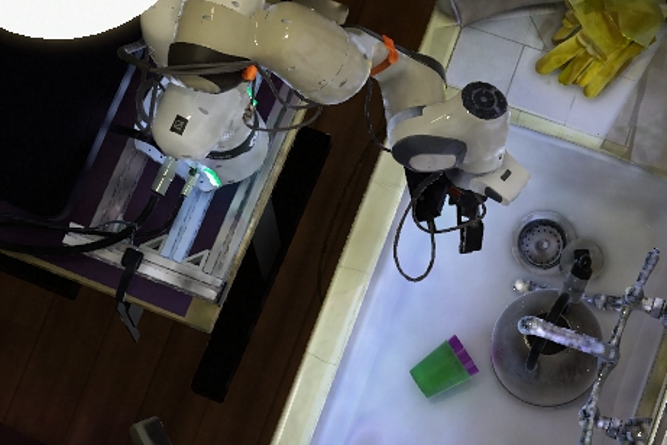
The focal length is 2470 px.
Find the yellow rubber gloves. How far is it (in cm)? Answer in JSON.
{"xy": [608, 19], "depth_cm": 413.4}
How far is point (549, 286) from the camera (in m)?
4.253
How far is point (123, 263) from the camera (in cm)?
406.0
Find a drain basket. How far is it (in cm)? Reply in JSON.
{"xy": [551, 242], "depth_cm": 429.8}
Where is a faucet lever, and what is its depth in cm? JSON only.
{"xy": [644, 274], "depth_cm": 387.3}
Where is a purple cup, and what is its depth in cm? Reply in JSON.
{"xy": [468, 366], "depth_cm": 416.3}
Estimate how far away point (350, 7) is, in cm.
518.3
